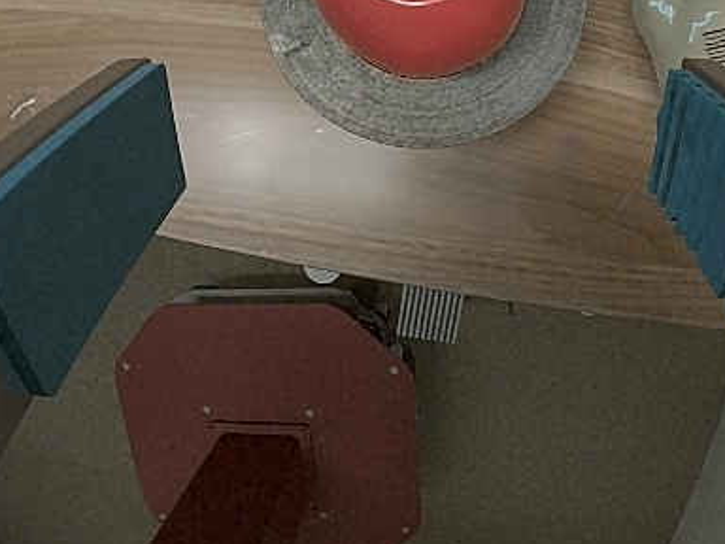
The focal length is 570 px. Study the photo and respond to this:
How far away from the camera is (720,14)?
17.1 centimetres

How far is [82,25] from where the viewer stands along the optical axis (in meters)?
0.262

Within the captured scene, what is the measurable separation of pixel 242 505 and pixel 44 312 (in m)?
0.737

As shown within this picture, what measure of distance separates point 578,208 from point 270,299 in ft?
2.480

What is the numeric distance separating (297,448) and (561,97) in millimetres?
760

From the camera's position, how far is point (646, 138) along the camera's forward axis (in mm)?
247

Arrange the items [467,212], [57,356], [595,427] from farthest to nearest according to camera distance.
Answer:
1. [595,427]
2. [467,212]
3. [57,356]

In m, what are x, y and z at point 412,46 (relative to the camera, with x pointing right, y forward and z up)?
(0.015, 0.165, 0.069)

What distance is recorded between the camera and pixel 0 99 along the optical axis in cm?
27.6

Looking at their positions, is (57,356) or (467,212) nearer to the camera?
(57,356)

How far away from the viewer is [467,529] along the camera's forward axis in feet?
4.245

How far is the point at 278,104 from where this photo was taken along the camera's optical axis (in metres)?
0.262

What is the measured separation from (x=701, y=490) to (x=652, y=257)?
1.283 m

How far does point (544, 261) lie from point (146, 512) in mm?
1460

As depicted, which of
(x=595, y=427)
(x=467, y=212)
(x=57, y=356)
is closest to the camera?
(x=57, y=356)

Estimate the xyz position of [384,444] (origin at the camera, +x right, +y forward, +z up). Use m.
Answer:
(0.032, 0.904, -0.281)

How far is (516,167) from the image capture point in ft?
0.843

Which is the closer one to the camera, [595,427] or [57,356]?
[57,356]

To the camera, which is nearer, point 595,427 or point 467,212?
point 467,212

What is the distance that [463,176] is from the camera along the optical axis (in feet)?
0.855

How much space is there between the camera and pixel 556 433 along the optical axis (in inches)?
47.79

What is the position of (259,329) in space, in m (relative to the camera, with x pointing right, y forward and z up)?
(-0.159, 0.879, -0.091)

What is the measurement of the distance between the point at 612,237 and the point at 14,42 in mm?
342
